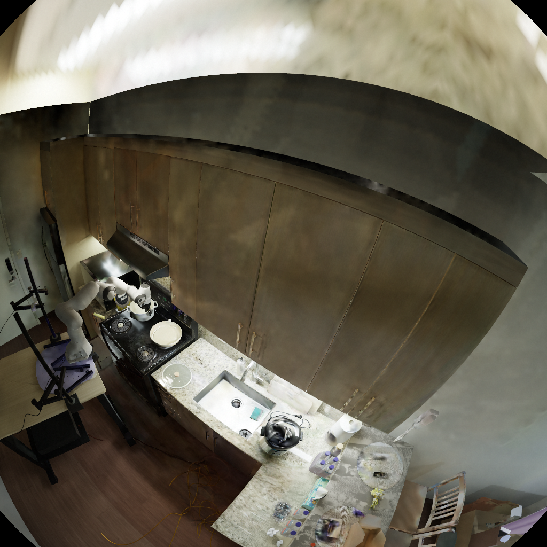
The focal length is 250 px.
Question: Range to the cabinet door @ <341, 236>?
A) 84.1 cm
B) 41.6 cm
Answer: A

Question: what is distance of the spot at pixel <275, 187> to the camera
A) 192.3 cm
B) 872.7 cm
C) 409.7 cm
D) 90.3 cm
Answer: D

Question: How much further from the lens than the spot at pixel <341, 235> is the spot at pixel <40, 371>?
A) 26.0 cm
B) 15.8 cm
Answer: A

